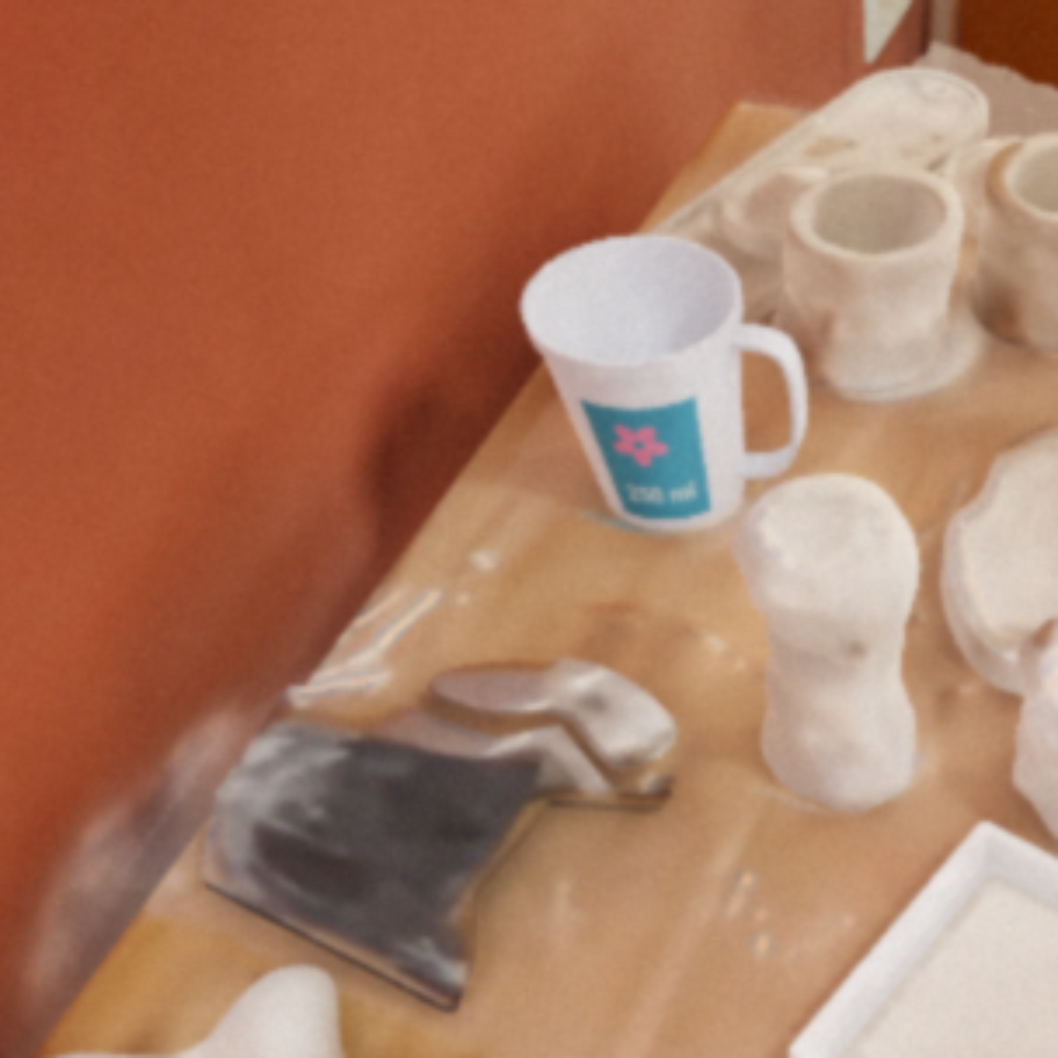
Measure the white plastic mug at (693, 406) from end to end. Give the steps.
True size ≈ 11.7 cm
Endpoints: (612, 237), (737, 499)
Apparent size = √((737 − 612)² + (499 − 237)²) = 290 px
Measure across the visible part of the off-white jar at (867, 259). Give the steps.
True size ≈ 10.3 cm
Endpoints: (855, 392), (877, 164)
Apparent size = √((877 − 855)² + (392 − 164)²) = 229 px
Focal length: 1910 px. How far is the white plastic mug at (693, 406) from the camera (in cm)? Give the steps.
Depth = focal length × true size / apparent size = 1910 × 11.7 / 290 = 77.1 cm
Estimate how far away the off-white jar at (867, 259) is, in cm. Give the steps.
Depth = focal length × true size / apparent size = 1910 × 10.3 / 229 = 85.9 cm
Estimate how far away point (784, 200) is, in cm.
89.9
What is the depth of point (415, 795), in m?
0.671
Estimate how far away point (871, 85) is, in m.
1.014
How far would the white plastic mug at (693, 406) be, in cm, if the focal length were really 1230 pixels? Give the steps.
Depth = focal length × true size / apparent size = 1230 × 11.7 / 290 = 49.6 cm
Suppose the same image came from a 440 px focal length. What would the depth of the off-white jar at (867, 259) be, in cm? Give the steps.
Depth = focal length × true size / apparent size = 440 × 10.3 / 229 = 19.8 cm
